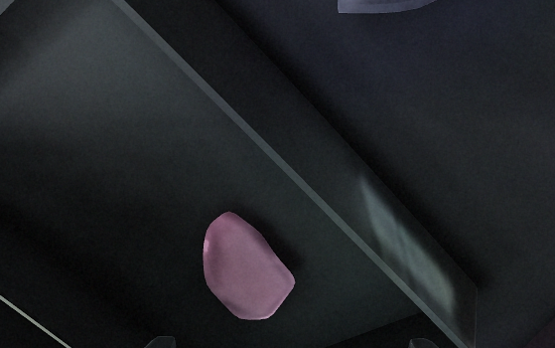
Operator: how far is it pixel 201,309 to pixel 339,97
Answer in inches. A rough figure will do.
Robot: 4 inches
Operator: how far is it pixel 433,154 to pixel 146,108
Answer in inches. A rough figure will do.
Robot: 3 inches
Operator: how far is it pixel 182,54 to pixel 435,16
Answer in inches. A rough figure will do.
Robot: 2 inches
Operator: How far does the camera sit from pixel 433,154 (inches)? A rough figure will do.
Robot: 7 inches
Operator: what is distance of pixel 182,54 to the camera
Answer in inches. A rough figure will do.
Robot: 6 inches
Operator: what depth is pixel 292,232 at
Answer in inches. A rough figure will do.
Robot: 8 inches
Operator: Pixel 435,16 is how far from the camera (inches)? A rough figure will do.
Robot: 6 inches
